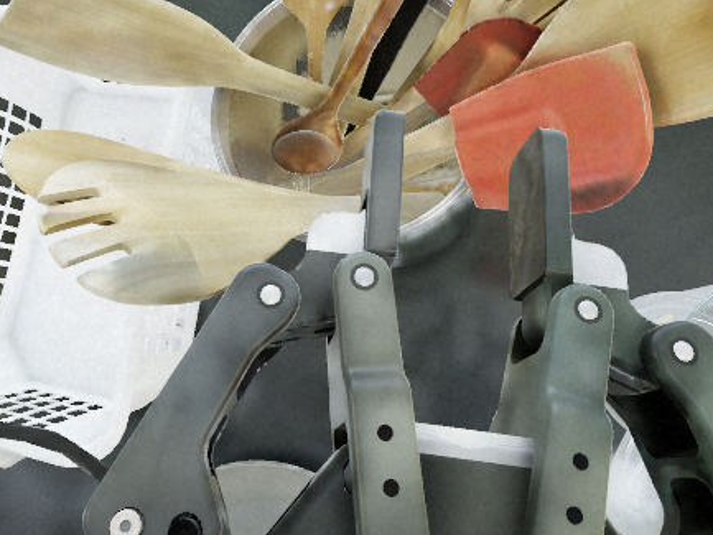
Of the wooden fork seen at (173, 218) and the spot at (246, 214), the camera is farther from the spot at (246, 214).
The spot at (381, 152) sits 5.5 in from the camera.
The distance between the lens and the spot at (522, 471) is 4.8 in.
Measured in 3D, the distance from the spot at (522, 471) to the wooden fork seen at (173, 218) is 5.6 in.
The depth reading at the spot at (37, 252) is 19.3 in.
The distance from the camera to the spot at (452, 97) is 10.9 in.
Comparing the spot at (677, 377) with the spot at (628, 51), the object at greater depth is the spot at (628, 51).
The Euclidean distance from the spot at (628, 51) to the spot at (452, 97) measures 3.6 in.
